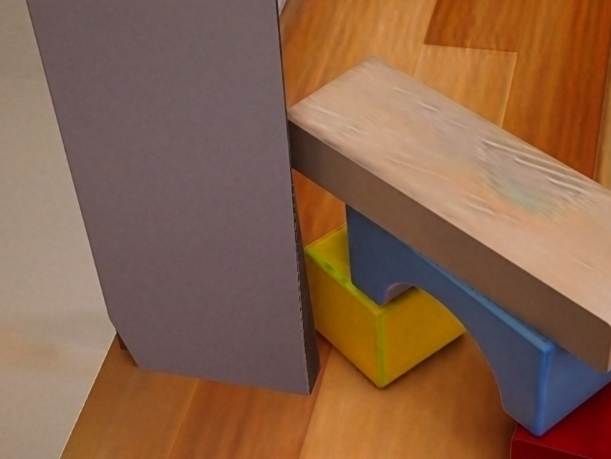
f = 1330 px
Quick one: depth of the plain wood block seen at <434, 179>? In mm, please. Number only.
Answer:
270
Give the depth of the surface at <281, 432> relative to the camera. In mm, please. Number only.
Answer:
319
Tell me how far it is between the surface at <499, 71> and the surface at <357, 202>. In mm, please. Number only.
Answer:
145
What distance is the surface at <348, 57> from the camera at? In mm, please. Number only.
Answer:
423
